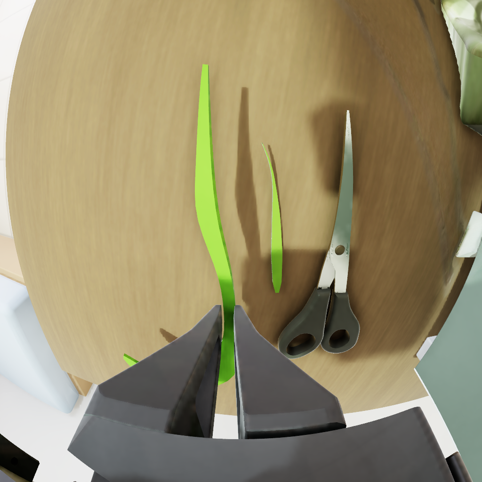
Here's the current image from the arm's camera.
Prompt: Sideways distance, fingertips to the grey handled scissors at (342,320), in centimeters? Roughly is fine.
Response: Around 7 cm right.

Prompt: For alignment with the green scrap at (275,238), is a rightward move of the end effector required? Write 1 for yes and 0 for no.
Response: 1

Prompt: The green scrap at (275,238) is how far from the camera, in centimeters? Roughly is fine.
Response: Its depth is about 12 cm.

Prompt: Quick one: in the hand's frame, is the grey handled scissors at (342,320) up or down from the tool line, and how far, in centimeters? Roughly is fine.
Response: Go 2 cm down.

